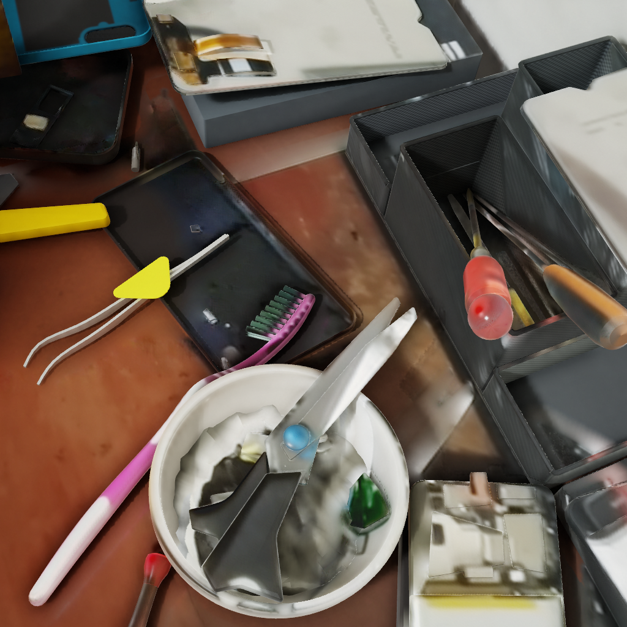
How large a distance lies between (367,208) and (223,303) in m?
0.098

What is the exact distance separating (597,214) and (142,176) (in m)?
0.238

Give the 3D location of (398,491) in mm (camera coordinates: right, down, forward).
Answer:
(36, 75, 390)

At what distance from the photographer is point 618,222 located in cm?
38.0

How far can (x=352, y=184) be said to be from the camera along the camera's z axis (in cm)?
50.6

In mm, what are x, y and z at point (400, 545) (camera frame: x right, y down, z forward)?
(38, 101, 402)

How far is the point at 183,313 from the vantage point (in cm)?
45.8

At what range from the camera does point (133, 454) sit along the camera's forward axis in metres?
0.423

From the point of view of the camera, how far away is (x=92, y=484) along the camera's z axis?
41.4 centimetres

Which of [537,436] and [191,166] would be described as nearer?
[537,436]

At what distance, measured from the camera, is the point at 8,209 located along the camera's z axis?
18.98 inches

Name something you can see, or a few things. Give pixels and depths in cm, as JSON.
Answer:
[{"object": "red screwdriver", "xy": [480, 278], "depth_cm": 36.9}, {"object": "pink toothbrush", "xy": [296, 308], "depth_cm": 45.5}, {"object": "curved tweezers", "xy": [129, 308], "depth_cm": 44.9}, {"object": "scissors", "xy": [229, 565], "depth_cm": 36.1}]

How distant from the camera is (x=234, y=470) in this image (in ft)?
1.333

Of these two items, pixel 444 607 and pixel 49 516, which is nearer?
pixel 444 607

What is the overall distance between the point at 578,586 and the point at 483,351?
0.112m

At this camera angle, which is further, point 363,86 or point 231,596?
point 363,86

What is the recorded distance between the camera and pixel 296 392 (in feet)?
1.379

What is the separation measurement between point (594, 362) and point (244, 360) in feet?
0.572
